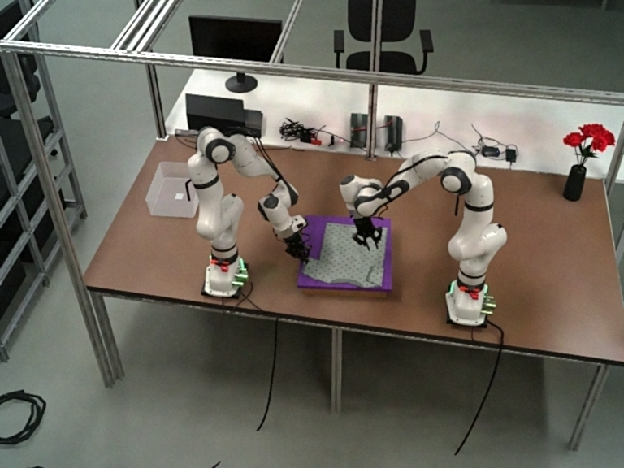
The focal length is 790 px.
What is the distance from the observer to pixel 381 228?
3403 millimetres

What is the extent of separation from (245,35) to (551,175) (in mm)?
1874

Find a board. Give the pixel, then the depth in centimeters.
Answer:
[303, 283], 344.9 centimeters

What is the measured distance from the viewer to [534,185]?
13.262 feet

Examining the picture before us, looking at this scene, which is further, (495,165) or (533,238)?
(495,165)

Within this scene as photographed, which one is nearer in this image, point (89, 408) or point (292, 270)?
point (292, 270)

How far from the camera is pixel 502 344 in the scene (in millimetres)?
3265

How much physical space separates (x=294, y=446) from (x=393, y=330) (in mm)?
845

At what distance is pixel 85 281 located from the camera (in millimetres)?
3577

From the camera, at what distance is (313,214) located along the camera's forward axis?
3.895 meters

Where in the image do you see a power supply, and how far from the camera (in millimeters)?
(392, 135), 4307 millimeters

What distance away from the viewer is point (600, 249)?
3.694 meters

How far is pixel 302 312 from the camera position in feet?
11.238

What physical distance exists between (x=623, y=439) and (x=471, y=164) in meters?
1.695

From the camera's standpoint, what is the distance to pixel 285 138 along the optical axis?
4.351 meters

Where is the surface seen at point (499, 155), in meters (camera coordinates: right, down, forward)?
(1.004, -0.420, 4.217)

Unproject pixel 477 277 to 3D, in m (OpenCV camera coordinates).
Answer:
(0.683, 0.180, 3.252)

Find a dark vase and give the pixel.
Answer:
(575, 181)

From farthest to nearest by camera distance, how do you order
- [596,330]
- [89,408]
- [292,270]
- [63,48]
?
[89,408]
[292,270]
[596,330]
[63,48]

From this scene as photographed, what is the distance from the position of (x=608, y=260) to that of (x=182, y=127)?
2380mm
